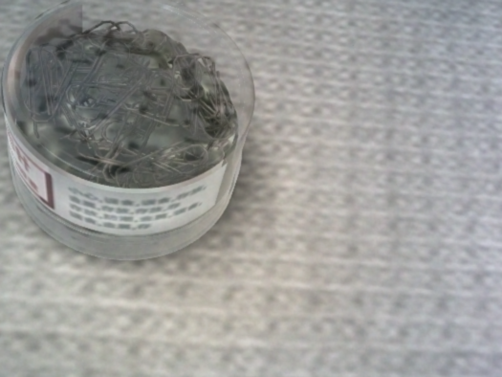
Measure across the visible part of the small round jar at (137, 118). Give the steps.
True size ≈ 5.5 cm
Opposite edges: (4, 118), (251, 118)
Size in the image = 251 - 4 = 247 px
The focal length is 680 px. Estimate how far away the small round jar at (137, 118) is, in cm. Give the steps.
Distance from the camera = focal length × true size / size in the image = 680 × 5.5 / 247 = 15.1 cm
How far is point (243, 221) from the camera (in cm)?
18.6
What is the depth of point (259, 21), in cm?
22.7
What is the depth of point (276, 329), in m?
0.171
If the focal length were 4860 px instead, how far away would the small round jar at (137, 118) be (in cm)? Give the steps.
Distance from the camera = focal length × true size / size in the image = 4860 × 5.5 / 247 = 108.2 cm
